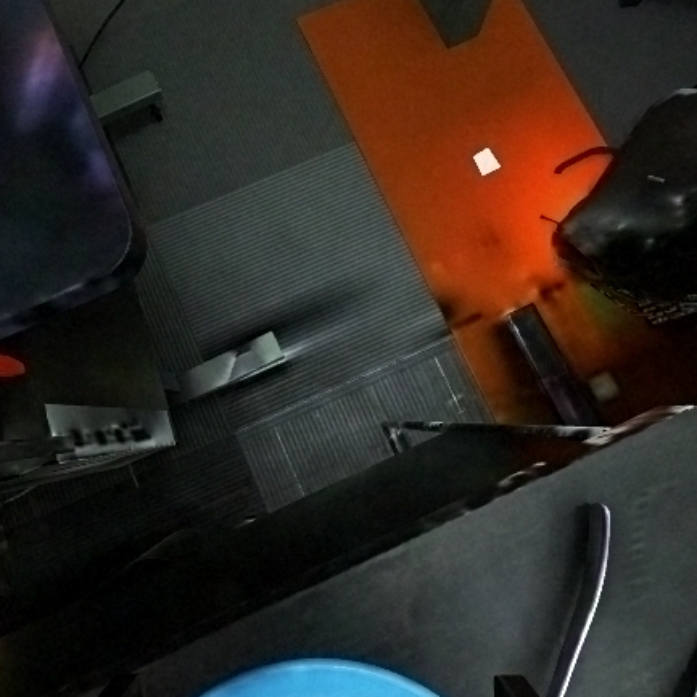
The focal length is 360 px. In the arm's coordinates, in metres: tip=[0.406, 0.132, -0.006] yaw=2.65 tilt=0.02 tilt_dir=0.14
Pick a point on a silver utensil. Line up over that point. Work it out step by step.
Silver utensil: at (585, 615)
Going straight down, the gripper lands at: (323, 597)
Offset right in the image: about 0.096 m
Offset up in the image: about 0.000 m
Image right, in the arm's axes = (cos(yaw), sin(yaw)) = (cos(2.65), sin(2.65)) = (-0.882, 0.472)
Image up, in the arm's axes = (-sin(yaw), cos(yaw)) = (-0.472, -0.882)
Move = offset right * image right + offset up * image up = 0.096 * (-0.882, 0.472) + 0.000 * (-0.472, -0.882) = (-0.085, 0.045) m
New position = tip + move = (0.406, 0.132) + (-0.085, 0.045) = (0.321, 0.177) m
Distance to move = sqrt((-0.085)^2 + 0.045^2) = 0.096 m
Lined up before moving (within 0.02 m)? 0.096 >= 0.02, so no
